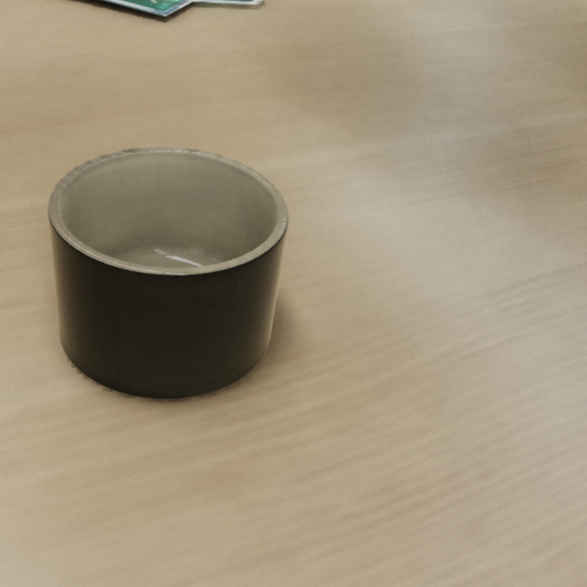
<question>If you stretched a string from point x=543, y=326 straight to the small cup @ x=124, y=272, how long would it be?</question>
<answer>~12.6 cm</answer>
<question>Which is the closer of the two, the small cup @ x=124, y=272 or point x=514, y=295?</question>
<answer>The small cup @ x=124, y=272 is nearer the lens.</answer>
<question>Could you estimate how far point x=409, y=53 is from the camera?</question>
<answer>It's 40.3 cm away.</answer>
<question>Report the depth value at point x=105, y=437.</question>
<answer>Somewhere near 19.5 cm.</answer>
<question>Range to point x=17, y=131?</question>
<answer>Looks like 30.1 cm.</answer>
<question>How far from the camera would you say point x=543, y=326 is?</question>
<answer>Close to 24.6 cm.</answer>
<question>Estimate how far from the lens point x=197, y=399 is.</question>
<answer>Close to 20.8 cm.</answer>
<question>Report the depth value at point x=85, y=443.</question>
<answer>Around 19.3 cm.</answer>
